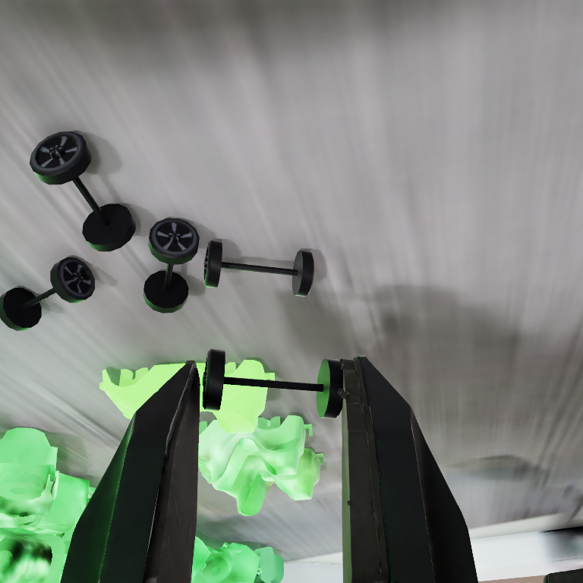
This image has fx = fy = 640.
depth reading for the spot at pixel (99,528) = 103 mm.
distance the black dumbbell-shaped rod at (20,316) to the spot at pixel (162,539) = 108 mm.
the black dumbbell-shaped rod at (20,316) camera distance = 182 mm.
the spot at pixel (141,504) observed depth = 99 mm.
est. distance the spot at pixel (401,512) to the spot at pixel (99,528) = 48 mm.
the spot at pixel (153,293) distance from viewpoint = 176 mm.
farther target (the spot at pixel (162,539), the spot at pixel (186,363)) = The spot at pixel (186,363).
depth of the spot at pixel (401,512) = 97 mm.
